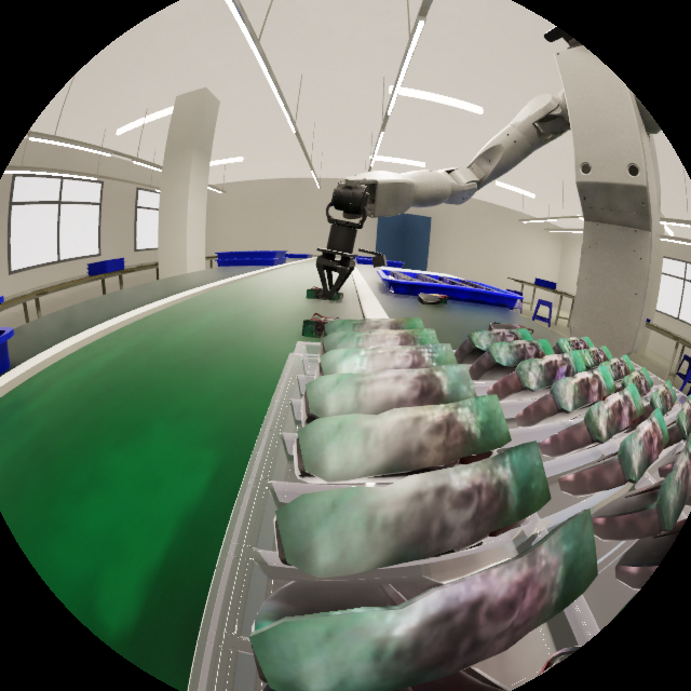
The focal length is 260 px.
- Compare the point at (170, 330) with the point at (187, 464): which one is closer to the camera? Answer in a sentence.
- Between the point at (170, 330) and the point at (187, 464), the lens is nearest to the point at (187, 464).
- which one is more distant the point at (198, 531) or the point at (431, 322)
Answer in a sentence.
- From the camera's viewpoint, the farther of the point at (198, 531) and the point at (431, 322) is the point at (431, 322).
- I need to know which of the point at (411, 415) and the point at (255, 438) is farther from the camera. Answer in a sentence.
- When the point at (411, 415) and the point at (255, 438) are compared by camera distance, the farther is the point at (255, 438).
